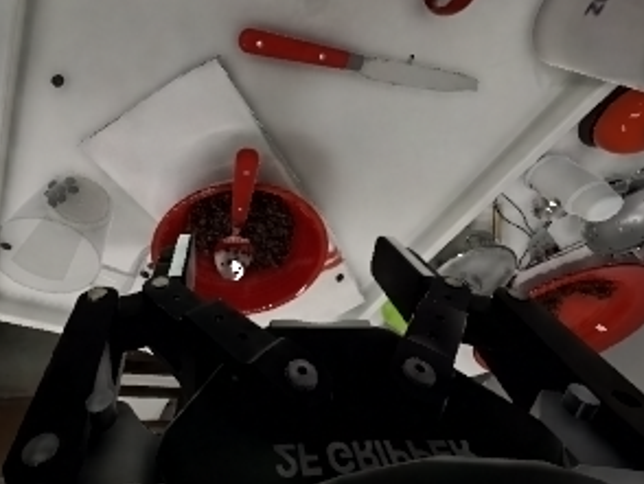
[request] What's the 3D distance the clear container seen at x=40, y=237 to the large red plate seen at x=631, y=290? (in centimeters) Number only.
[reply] 75.3
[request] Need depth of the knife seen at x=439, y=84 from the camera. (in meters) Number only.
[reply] 0.314
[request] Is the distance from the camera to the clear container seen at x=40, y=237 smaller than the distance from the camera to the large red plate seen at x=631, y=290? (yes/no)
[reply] yes
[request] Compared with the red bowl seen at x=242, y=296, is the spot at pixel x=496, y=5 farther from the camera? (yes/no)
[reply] no
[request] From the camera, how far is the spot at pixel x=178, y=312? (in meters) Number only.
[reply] 0.093
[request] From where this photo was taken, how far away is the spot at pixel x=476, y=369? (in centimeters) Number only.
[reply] 70.6
